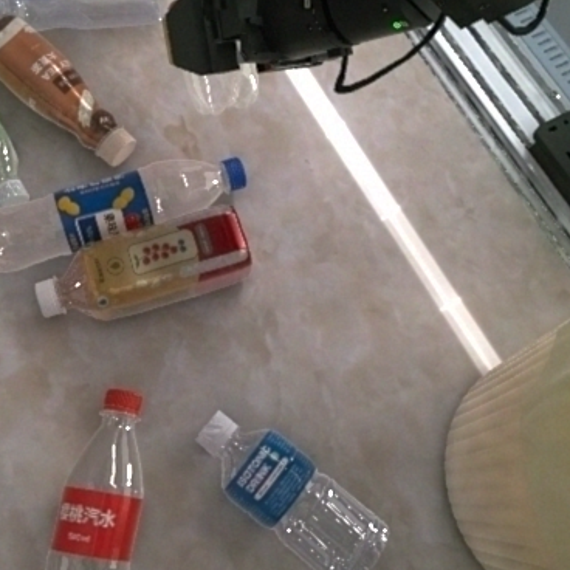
Question: distance camera the clear bluish plastic bottle @ (141, 5)
Answer in centimeters.
Answer: 67.0 cm

Question: At what distance from the camera does the brown plastic bottle @ (41, 75) appear (centimeters)?
Answer: 61.7 cm

Question: camera distance: the spot at pixel (536, 195) less than the spot at pixel (226, 217)?
Answer: no

Question: Quick one: the spot at pixel (493, 476) nearer the lens than the spot at pixel (13, 288)?
Answer: yes

Question: Let me know the depth of the spot at pixel (51, 357). Answer in centimeters.
Answer: 59.7 cm

Question: What's the as-the-crow-flies distance from the clear bluish plastic bottle @ (141, 5) to the brown plastic bottle @ (41, 75) (centimeters)?
Answer: 13.0 cm

